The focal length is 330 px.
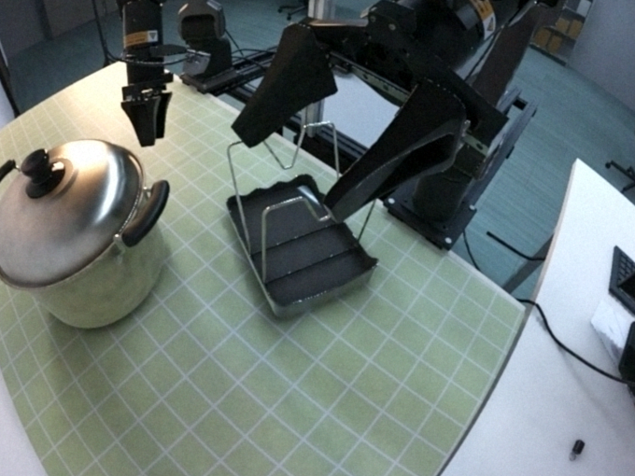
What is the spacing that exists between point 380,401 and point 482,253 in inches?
50.94

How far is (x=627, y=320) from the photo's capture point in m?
0.414

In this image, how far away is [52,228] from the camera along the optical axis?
249 mm

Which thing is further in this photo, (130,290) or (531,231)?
(531,231)

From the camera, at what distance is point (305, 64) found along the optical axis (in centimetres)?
17.1

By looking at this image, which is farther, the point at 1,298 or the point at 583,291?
the point at 583,291

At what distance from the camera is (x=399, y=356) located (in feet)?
1.219

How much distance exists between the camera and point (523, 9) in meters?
0.168

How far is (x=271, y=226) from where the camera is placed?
0.468 m

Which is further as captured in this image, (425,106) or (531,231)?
(531,231)

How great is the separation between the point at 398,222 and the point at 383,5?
1.254 feet

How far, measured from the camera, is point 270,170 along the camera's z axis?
0.541 meters

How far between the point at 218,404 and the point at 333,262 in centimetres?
22.9

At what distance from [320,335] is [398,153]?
0.290 metres

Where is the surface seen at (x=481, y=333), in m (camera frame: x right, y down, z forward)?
(0.216, 0.126, 0.393)

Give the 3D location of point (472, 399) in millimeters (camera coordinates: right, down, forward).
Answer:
(185, 195, 339)

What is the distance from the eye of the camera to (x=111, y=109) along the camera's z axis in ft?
2.111
